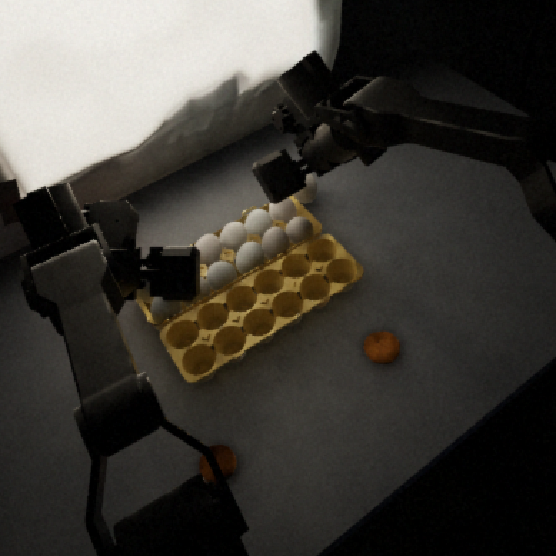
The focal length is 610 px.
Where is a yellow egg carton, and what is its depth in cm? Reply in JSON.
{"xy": [332, 260], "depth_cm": 82.1}
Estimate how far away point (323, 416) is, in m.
0.71
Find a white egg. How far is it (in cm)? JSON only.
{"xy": [298, 229], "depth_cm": 84.2}
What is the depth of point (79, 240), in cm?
57.7
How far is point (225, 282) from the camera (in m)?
0.81
